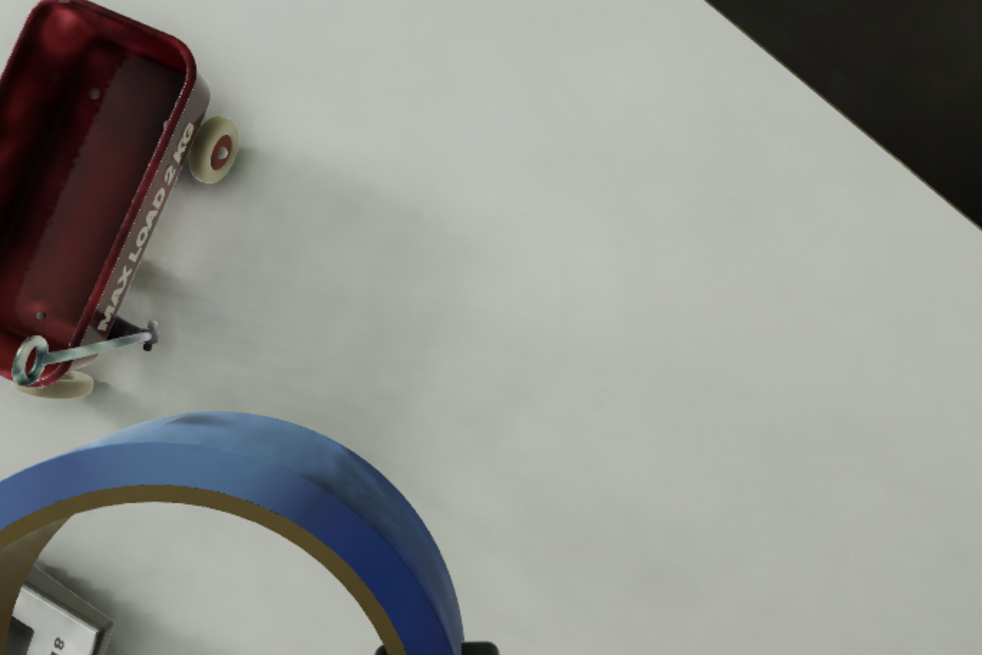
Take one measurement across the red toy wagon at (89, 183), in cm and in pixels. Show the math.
Actual span: about 10.1 cm
Edge pixels: (4, 377), (157, 29)
Apparent span = sqrt((157 - 4)^2 + (377 - 29)^2) = 380 px
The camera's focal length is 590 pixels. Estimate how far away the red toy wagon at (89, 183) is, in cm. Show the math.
Distance from the camera = focal length * actual span / apparent span = 590 * 10.1 / 380 = 15.7 cm
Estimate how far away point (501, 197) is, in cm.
19.3
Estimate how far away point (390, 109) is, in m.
0.195
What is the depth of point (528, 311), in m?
0.192
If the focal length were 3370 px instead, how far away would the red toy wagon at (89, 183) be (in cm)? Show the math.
Distance from the camera = focal length * actual span / apparent span = 3370 * 10.1 / 380 = 89.6 cm
